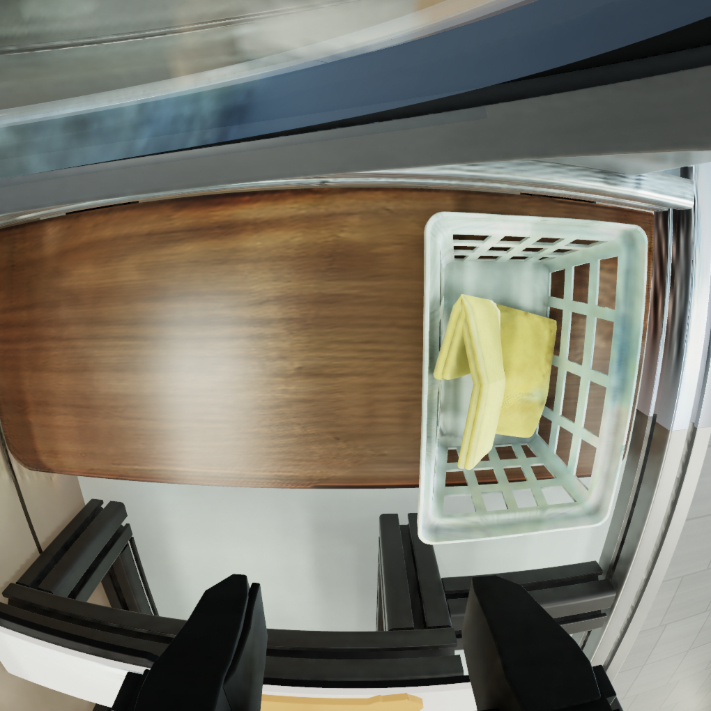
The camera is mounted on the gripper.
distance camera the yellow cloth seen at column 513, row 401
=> 0.228 metres
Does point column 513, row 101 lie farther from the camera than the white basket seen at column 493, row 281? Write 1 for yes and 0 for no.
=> 0
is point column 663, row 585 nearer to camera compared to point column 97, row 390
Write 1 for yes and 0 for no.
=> 0
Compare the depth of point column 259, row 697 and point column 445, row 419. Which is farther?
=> point column 445, row 419
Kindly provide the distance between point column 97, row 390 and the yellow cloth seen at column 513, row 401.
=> 0.245 metres
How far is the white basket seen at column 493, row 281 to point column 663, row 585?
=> 1.894 metres
